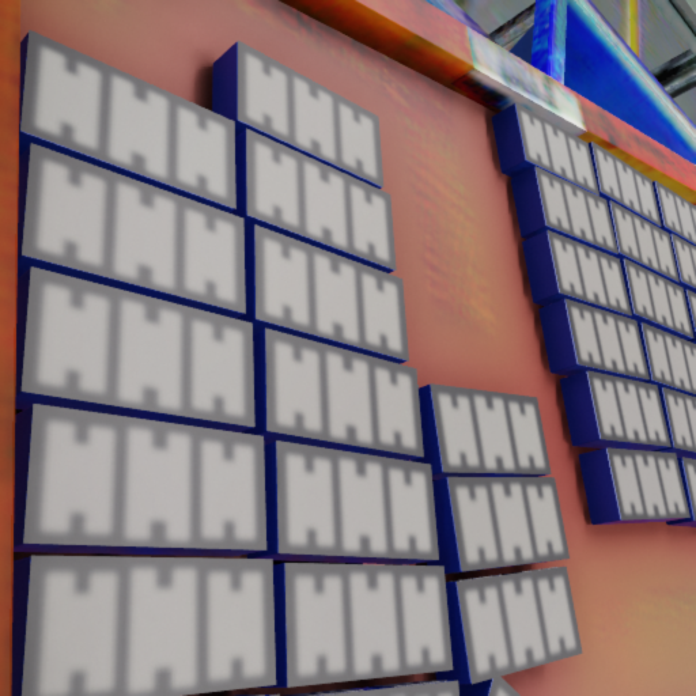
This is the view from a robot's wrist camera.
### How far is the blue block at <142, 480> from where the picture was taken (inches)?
The blue block at <142, 480> sits about 5.1 in away.

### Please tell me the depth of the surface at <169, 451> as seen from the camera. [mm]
About 135 mm from the camera.

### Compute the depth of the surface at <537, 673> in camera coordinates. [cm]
Depth: 19.8 cm.

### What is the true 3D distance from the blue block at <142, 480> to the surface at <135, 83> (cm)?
I'd say 7.4 cm.

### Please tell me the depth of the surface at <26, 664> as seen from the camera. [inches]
Maybe 4.3 in.

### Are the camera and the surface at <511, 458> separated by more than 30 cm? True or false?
False.

